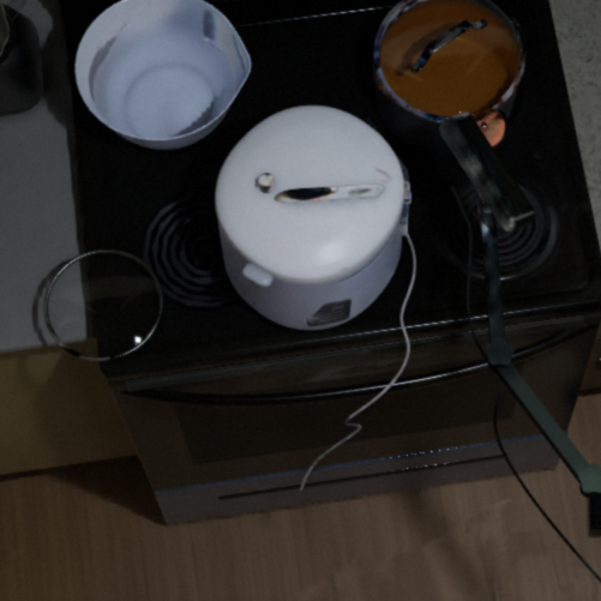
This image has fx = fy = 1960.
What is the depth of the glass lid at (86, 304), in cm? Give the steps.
True size ≈ 17.6 cm
Edge pixels: (43, 304), (162, 304)
Apparent size = 162 - 43 = 119 px
Distance from the camera = focal length × true size / apparent size = 1960 × 17.6 / 119 = 289.9 cm
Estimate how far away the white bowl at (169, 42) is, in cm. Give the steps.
True size ≈ 24.1 cm
Edge pixels: (92, 21), (227, 111)
Apparent size = √((227 - 92)² + (111 - 21)²) = 162 px
Distance from the camera = focal length × true size / apparent size = 1960 × 24.1 / 162 = 291.6 cm
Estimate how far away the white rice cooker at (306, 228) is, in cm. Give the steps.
True size ≈ 32.7 cm
Edge pixels: (286, 326), (331, 107)
Apparent size = √((331 - 286)² + (326 - 107)²) = 224 px
Distance from the camera = focal length × true size / apparent size = 1960 × 32.7 / 224 = 286.1 cm
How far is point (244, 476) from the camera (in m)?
3.477
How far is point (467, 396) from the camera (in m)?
3.236
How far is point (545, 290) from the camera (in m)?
2.928
